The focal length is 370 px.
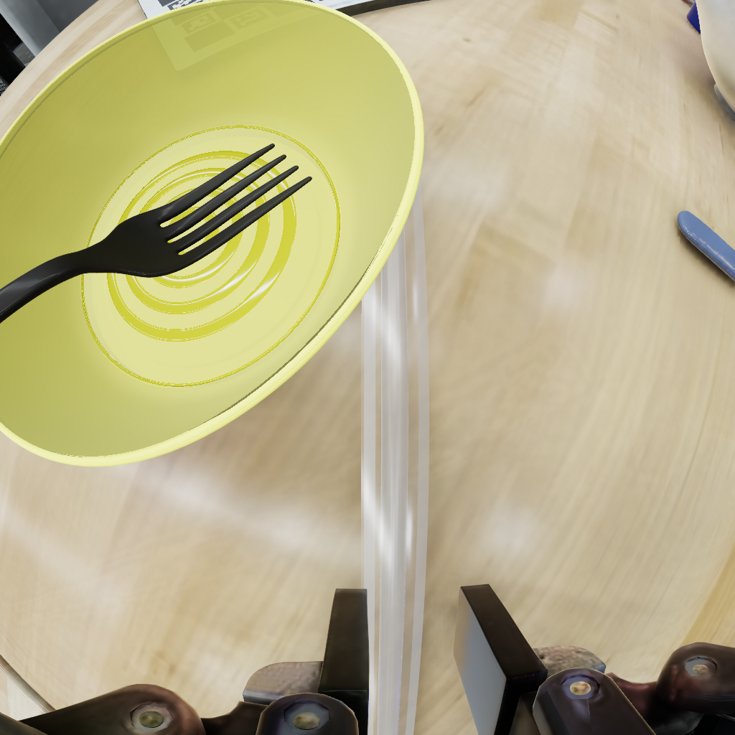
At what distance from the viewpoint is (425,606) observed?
87 millimetres

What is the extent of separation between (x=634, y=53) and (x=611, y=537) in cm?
25.3

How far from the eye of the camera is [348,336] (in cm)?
9.7

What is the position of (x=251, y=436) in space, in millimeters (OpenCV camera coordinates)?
(-30, 18, 93)

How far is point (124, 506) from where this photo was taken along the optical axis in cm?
9.0

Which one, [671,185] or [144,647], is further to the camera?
[671,185]

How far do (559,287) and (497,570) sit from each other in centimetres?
8.4

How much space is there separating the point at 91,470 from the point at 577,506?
0.148 meters

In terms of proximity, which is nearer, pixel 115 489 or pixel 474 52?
pixel 115 489

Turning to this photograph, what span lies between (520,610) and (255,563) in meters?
0.078

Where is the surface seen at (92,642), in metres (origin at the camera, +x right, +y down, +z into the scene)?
(-0.101, 0.100, 0.082)

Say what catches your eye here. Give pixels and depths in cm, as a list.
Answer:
- black fork (155, 257): 8.0 cm
- blue plastic utensil (720, 250): 9.8 cm

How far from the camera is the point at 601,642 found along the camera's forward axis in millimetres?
84

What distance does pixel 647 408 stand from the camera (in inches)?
3.71

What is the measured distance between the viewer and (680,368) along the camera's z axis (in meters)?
0.096

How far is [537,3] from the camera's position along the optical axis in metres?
0.123

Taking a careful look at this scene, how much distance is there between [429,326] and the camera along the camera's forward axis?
0.319ft
